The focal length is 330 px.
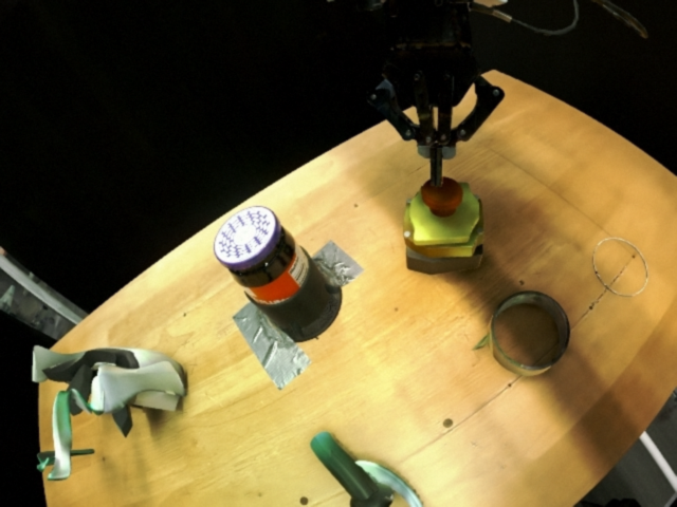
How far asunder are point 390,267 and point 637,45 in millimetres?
574

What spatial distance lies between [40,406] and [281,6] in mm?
971

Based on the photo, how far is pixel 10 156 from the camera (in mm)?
421

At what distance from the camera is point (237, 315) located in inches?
15.89

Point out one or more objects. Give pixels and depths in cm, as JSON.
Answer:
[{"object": "container", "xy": [269, 280], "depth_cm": 28.7}, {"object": "tape roll", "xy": [500, 358], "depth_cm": 26.8}, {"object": "black round holder", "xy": [278, 338], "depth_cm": 36.3}, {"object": "stop button", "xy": [435, 245], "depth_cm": 32.1}]

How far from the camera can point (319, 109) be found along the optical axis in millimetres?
759

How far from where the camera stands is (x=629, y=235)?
297mm

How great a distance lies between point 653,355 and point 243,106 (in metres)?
0.856

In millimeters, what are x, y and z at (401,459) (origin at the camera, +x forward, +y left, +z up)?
(256, -58, -191)

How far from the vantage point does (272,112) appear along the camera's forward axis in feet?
2.372

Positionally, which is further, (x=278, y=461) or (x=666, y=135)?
(x=666, y=135)

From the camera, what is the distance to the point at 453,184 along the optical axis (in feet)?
0.997

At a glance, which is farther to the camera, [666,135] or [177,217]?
[177,217]

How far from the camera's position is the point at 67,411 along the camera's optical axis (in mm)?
225

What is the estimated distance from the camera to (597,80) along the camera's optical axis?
41.8 centimetres

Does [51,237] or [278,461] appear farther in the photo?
[51,237]

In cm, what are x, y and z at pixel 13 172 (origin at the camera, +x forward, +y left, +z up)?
(44.6, 71.6, 17.8)

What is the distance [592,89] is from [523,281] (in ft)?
1.536
